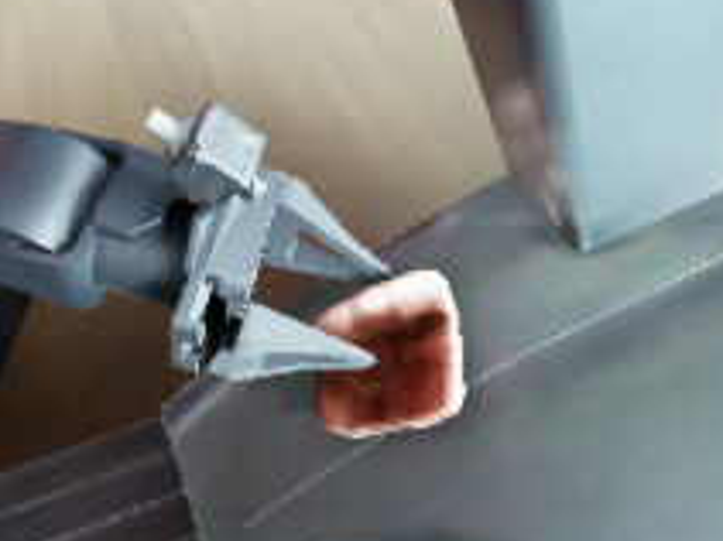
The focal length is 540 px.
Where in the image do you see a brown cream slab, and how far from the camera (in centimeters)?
[406,306], 31.1 centimeters

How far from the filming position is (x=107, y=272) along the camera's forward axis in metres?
0.265

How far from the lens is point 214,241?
0.266 meters

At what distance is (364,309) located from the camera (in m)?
0.319

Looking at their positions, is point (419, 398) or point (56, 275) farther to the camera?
point (419, 398)

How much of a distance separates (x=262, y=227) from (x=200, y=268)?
0.125 feet

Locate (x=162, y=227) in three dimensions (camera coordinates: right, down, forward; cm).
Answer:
(-9.7, -1.7, 26.5)

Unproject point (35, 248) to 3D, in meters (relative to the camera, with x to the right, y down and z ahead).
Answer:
(-0.149, -0.007, 0.252)

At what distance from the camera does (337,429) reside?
0.975 ft

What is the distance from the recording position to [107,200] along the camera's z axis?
255mm

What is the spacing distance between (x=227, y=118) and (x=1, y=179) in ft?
0.391

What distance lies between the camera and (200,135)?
0.661 feet

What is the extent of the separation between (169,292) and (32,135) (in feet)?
0.307

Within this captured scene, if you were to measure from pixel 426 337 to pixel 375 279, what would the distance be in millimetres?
49

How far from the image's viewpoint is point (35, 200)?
25.3cm

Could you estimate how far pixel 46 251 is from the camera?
25.3cm
